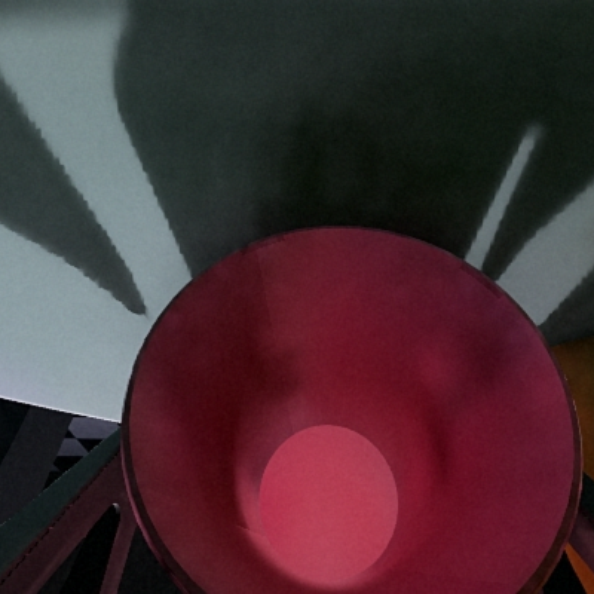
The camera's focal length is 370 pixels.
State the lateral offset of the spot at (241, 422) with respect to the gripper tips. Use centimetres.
2.4 cm left, approximately.
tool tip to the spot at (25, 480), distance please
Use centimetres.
Estimated at 23.5 cm.
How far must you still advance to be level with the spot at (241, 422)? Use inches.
0.4 in along the approach axis.
